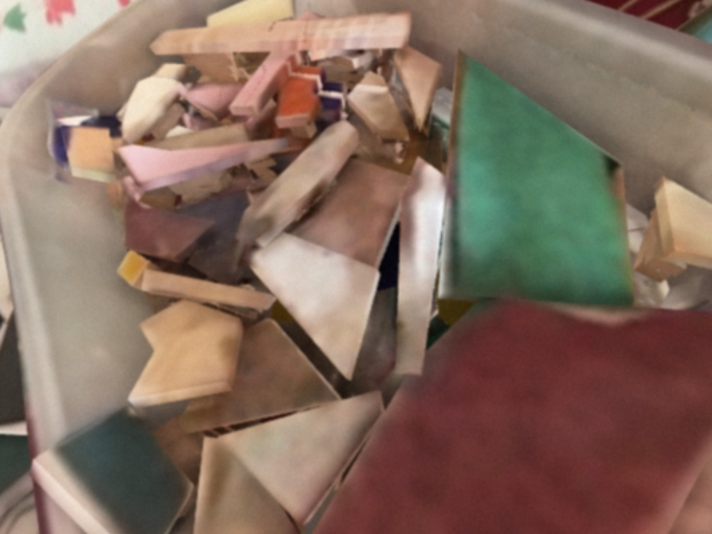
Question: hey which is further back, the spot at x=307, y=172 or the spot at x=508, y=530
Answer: spot at x=307, y=172

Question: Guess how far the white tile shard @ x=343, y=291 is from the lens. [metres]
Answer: 0.109

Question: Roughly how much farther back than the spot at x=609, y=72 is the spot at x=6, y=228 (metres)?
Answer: 0.029

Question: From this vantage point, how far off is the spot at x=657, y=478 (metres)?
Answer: 0.064

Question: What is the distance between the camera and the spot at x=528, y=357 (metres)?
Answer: 0.082

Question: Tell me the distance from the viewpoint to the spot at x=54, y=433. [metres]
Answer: 0.089

